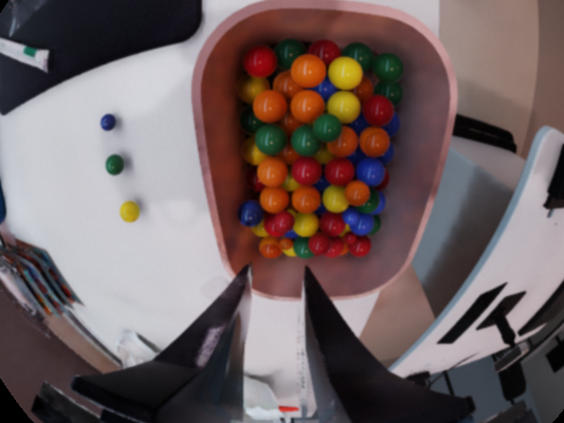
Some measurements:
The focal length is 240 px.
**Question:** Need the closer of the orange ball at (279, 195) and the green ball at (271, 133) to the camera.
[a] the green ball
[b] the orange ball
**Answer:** [a]

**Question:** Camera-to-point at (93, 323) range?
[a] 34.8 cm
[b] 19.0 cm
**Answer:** [a]

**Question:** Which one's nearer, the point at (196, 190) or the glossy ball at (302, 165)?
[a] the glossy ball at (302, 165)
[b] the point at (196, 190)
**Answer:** [a]

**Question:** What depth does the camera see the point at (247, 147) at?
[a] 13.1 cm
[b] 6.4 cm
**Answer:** [a]

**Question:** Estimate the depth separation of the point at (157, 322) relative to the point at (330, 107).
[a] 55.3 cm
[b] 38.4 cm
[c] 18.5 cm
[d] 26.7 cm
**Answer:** [c]

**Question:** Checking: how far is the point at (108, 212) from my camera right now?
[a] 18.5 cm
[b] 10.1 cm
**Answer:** [a]

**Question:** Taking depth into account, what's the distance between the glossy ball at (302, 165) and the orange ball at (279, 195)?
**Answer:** 2.2 cm

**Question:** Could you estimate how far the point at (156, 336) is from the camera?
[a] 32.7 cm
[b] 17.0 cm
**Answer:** [a]

